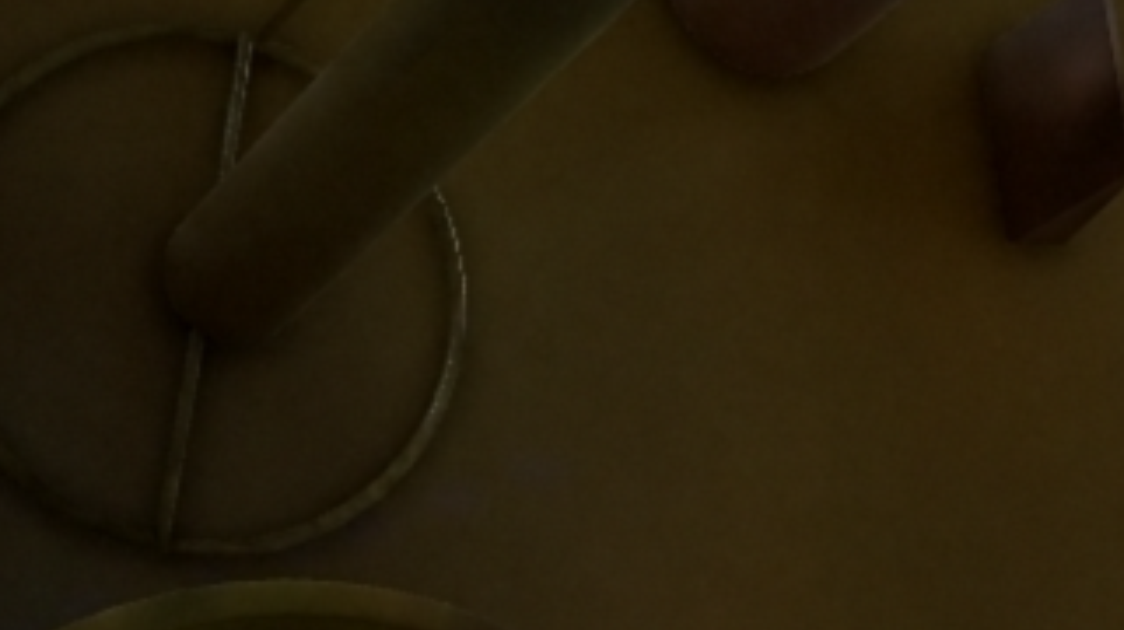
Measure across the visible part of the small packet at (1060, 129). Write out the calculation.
True size: about 7.3 cm
Edges: (1041, 10), (1078, 232)
Apparent size = sqrt((1078 - 1041)^2 + (232 - 10)^2) = 225 px
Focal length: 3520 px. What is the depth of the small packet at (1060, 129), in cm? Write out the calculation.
Depth = focal length * true size / apparent size = 3520 * 7.3 / 225 = 114.2 cm
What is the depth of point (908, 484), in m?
1.100
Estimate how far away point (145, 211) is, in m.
1.012
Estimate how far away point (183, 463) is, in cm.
98.7
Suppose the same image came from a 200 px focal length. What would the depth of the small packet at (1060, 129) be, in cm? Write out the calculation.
Depth = focal length * true size / apparent size = 200 * 7.3 / 225 = 6.5 cm
